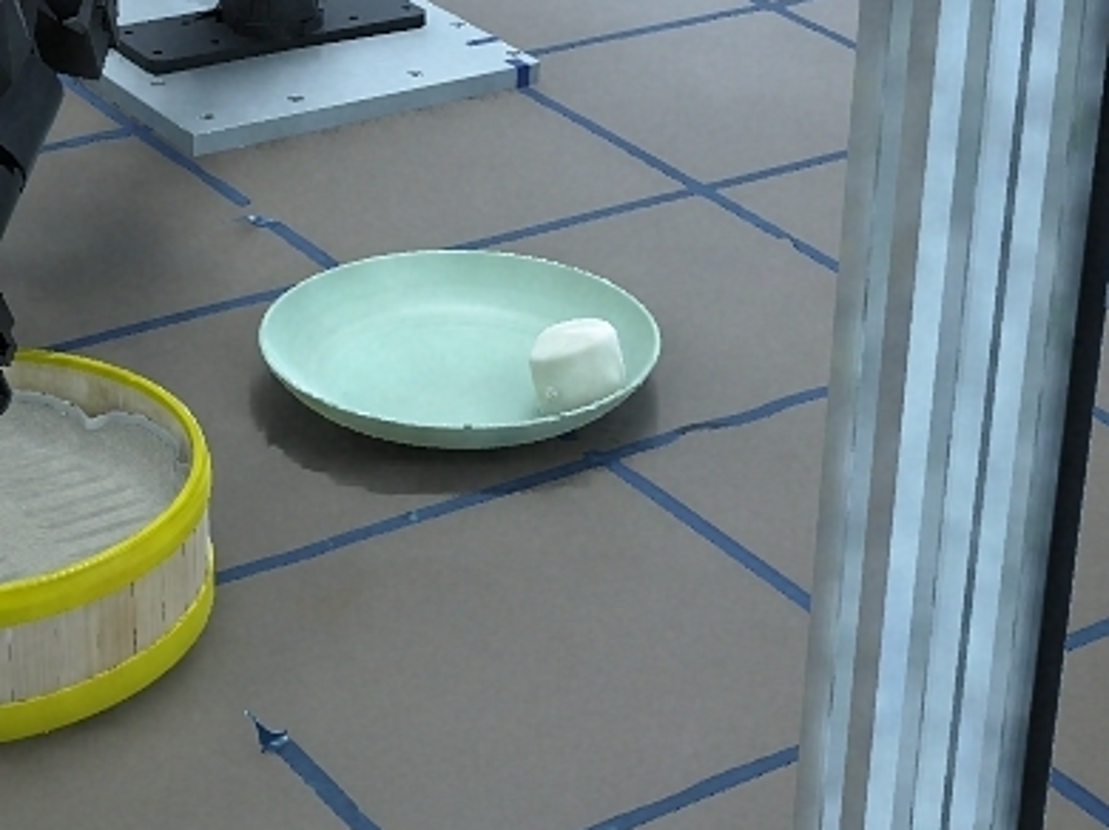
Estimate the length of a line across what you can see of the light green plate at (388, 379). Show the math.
True size ≈ 19.6 cm
Opposite edges: (261, 349), (659, 349)
Size in pixels = 659 - 261 = 398 px
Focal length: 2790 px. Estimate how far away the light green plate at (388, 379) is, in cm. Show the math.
Depth = focal length · true size / size in pixels = 2790 · 19.6 / 398 = 137.4 cm
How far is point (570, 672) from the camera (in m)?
1.164
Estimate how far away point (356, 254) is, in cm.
153.7
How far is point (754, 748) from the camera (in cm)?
112.0
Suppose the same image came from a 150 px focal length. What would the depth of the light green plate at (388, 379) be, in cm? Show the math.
Depth = focal length · true size / size in pixels = 150 · 19.6 / 398 = 7.4 cm
